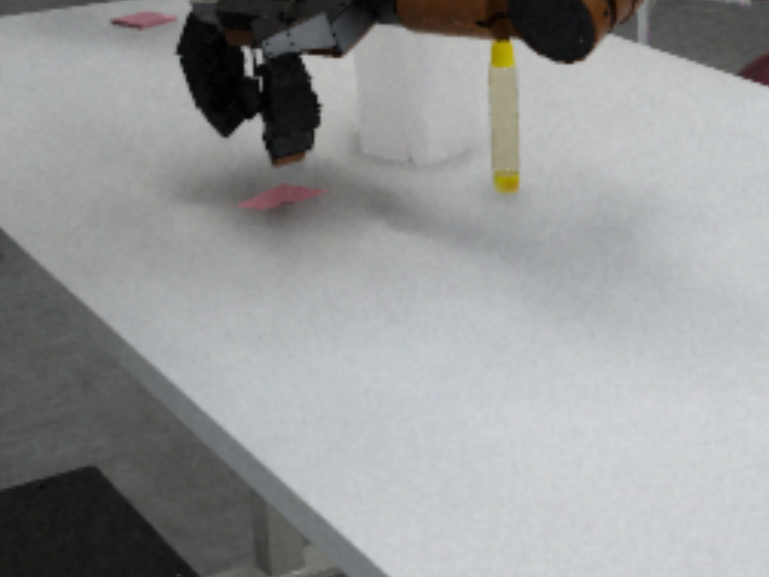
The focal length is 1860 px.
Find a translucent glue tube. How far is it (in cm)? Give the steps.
Pixel: (508, 120)
Opposite edges: (503, 67), (503, 191)
Span in the image = 191 - 67 = 124 px
Real span ≈ 10.7 cm
Distance = focal length · real span / span in the image = 1860 · 10.7 / 124 = 160.5 cm
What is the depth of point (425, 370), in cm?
122.0
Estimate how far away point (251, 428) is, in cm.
113.9
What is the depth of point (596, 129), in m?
1.75
